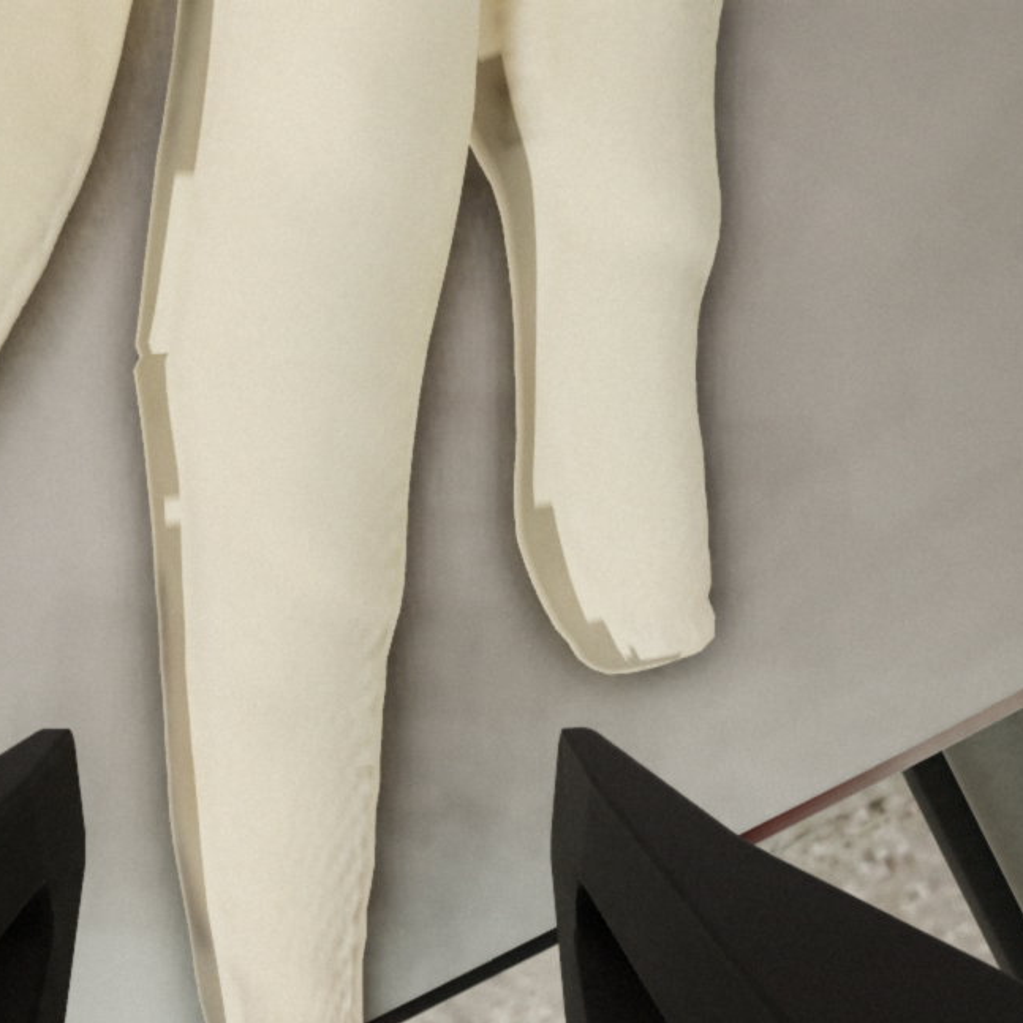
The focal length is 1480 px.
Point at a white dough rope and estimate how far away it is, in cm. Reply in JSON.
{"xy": [264, 672], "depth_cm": 17.3}
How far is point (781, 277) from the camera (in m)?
0.19
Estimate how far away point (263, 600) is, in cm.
17.2
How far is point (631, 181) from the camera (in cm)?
17.6
